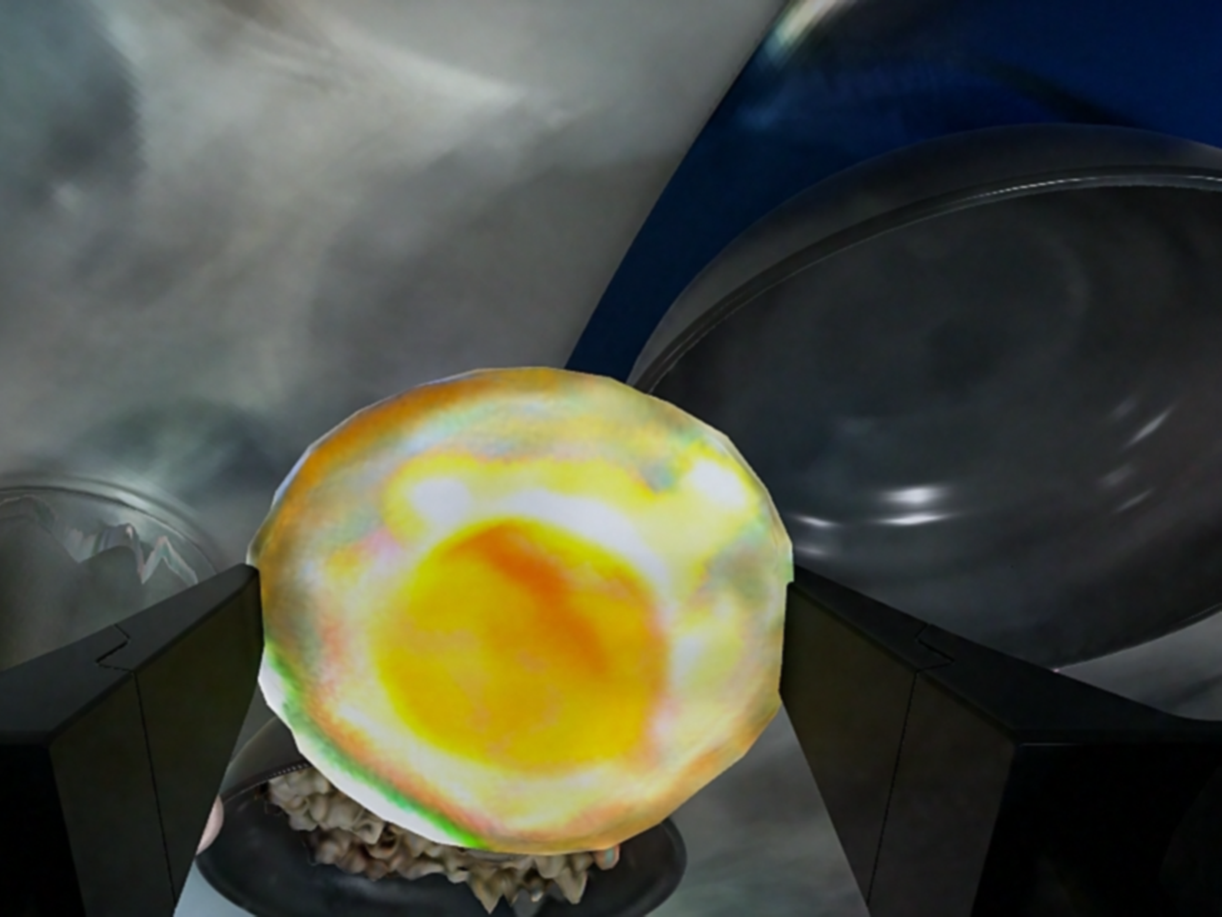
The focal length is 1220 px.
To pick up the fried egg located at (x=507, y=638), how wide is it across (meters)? 0.078 m.
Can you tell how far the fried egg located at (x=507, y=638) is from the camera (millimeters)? 180 mm.
